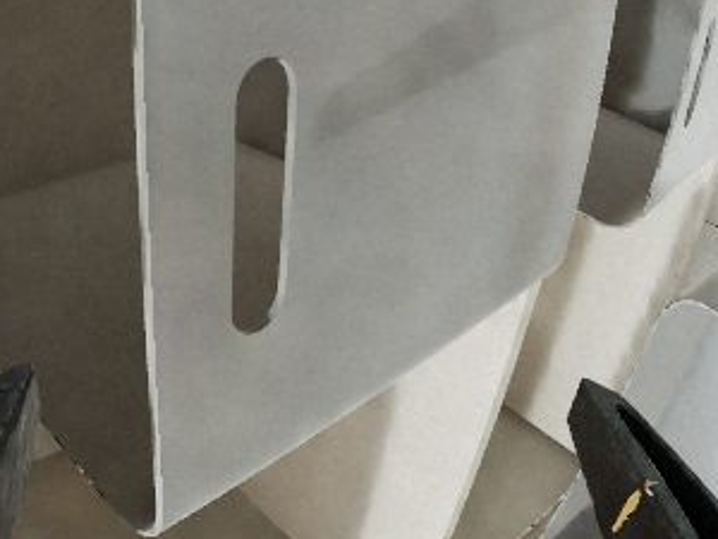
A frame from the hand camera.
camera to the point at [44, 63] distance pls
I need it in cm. 47.4 cm.
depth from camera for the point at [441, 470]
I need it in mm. 544 mm.
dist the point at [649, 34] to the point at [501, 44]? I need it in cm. 53.6 cm.
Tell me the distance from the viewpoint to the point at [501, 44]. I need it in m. 0.264 m.
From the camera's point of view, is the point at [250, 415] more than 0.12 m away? Yes.
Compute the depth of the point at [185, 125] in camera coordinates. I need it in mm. 161 mm.
